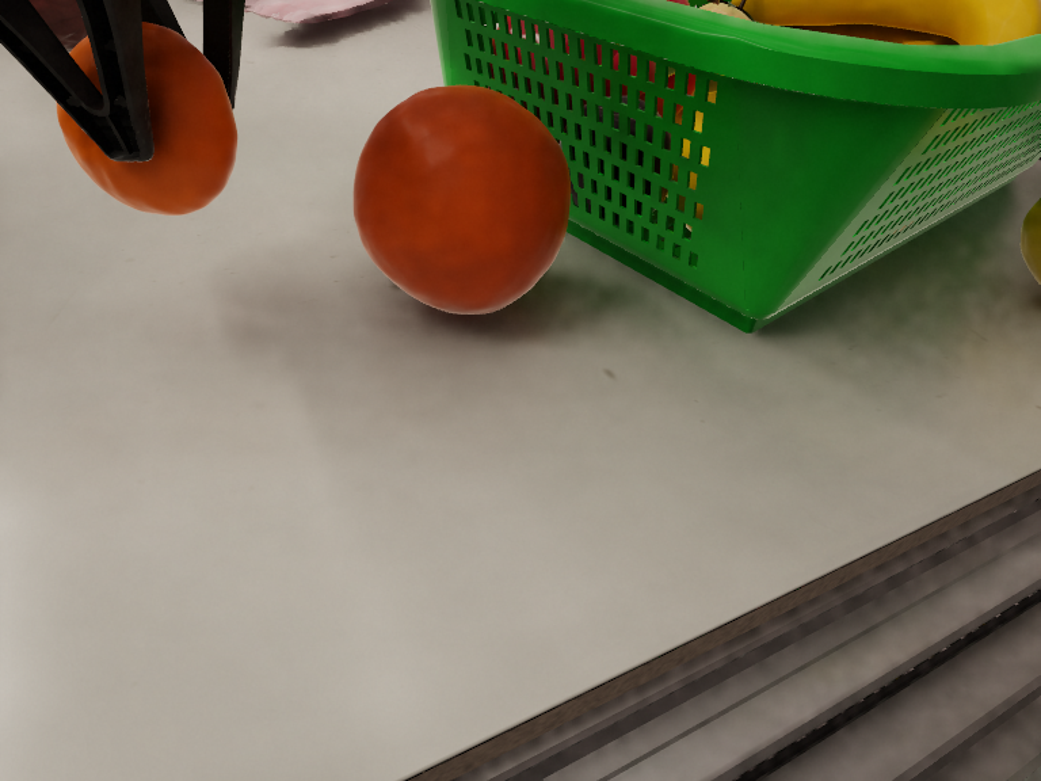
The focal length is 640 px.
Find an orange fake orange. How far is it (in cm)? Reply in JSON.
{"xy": [477, 171], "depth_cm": 18.5}
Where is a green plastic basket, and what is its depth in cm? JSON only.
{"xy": [903, 119], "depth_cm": 17.5}
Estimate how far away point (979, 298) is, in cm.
27.2
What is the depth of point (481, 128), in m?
0.19
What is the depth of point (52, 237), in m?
0.26
